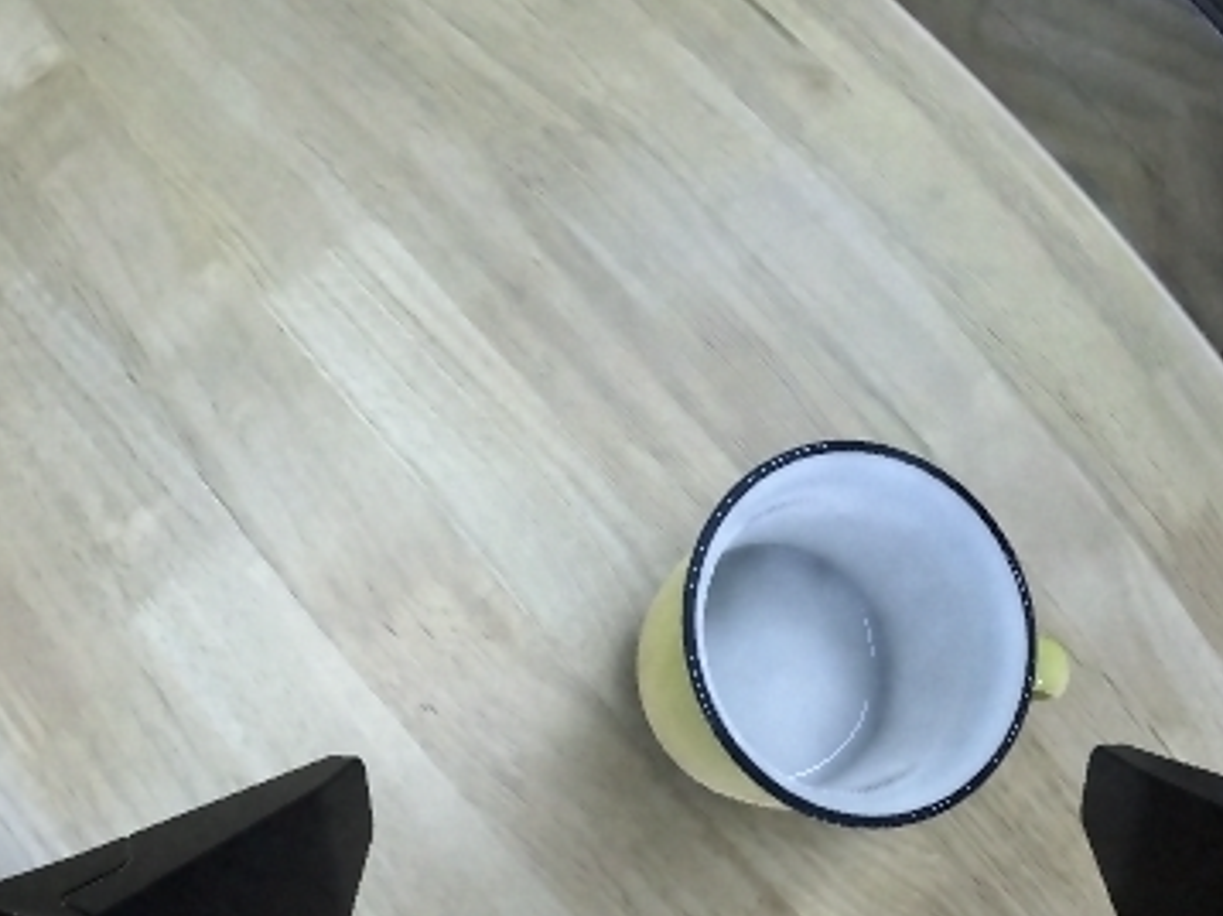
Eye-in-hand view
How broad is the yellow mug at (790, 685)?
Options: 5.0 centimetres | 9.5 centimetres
9.5 centimetres
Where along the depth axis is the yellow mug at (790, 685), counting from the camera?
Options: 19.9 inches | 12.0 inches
12.0 inches
